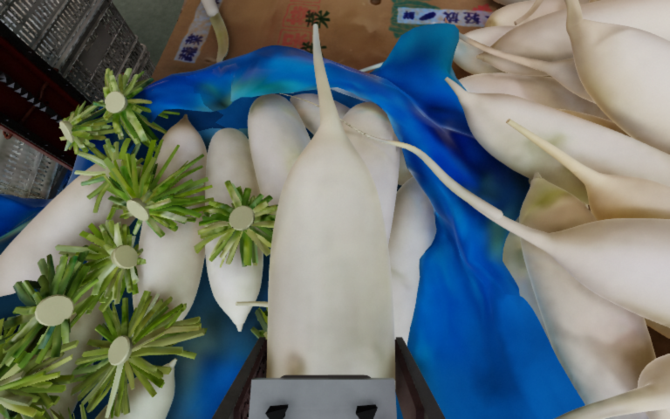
Which is closest to the camera between the spot at pixel (449, 204) and the white radish near (345, 288)?
Answer:
The white radish near (345, 288)
What's the depth of the spot at pixel (251, 19) in this frame? Answer in millimeters. Say it as you would aloud.
Answer:
Four hundred ninety-one millimetres
Distance of the spot at pixel (507, 154) from the lens? Answer in millimeters. Say it as you would aloud.
Answer:
Two hundred sixty-six millimetres
how much deeper in the frame is the spot at pixel (55, 53) than the spot at pixel (290, 149)
Answer in millimeters. Say it as you would aloud.
Answer:
Six hundred twenty-nine millimetres
How far away does the spot at pixel (226, 130) sit from the point where this was shot? Answer in millimeters. Say it as you would aloud.
Answer:
Three hundred sixty-one millimetres
How far do you reckon the white radish near (345, 288) is from the spot at pixel (290, 149)? Answer in millimeters. Say it as you would aloud.
Answer:
Two hundred nineteen millimetres
Report the depth value at the spot at pixel (283, 120). Answer in millimeters. Say it as you would aloud.
Answer:
Three hundred forty-two millimetres
How far apart are the spot at pixel (251, 19) and the spot at pixel (507, 154) in real space, point to point? Answer in millimeters. Say it as you would aloud.
Answer:
Four hundred thirty millimetres
